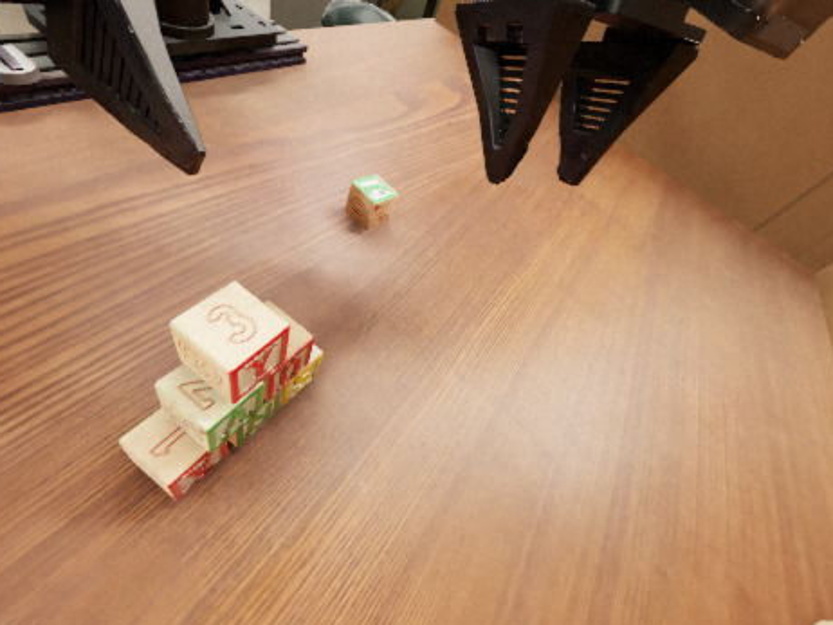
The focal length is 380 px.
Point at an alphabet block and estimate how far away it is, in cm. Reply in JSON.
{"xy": [228, 357], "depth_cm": 13.7}
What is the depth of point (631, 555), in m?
0.243
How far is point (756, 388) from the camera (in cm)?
39.4
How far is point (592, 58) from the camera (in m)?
0.216
